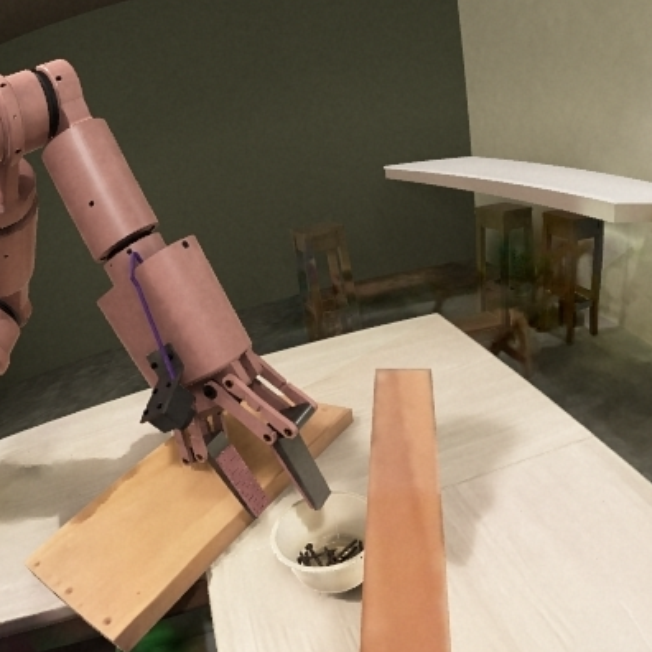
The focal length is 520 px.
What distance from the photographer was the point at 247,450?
1.812 ft

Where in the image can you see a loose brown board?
[96,560]

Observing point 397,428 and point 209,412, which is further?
point 209,412

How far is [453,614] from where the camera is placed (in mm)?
327

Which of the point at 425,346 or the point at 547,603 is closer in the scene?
the point at 547,603

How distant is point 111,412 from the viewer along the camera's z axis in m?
0.766

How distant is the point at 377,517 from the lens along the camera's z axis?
0.118 meters

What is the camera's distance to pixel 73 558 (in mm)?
431

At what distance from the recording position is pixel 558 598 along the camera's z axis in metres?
0.318

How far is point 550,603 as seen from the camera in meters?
0.315

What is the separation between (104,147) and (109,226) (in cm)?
5.3

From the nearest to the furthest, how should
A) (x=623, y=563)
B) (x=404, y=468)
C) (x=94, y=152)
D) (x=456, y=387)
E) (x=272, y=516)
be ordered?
(x=404, y=468)
(x=94, y=152)
(x=623, y=563)
(x=272, y=516)
(x=456, y=387)

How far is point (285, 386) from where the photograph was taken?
0.333 meters

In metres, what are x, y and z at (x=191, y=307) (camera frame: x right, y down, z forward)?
(-0.079, -0.013, 0.302)

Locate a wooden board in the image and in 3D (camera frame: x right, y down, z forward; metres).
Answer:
(417, 588), at (0.019, 0.056, 0.100)

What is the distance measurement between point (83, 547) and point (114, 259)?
1.010 ft

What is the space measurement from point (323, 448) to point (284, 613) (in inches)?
8.70

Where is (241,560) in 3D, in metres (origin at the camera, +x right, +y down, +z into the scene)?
(-0.080, 0.204, 0.424)

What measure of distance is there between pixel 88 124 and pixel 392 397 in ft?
0.888
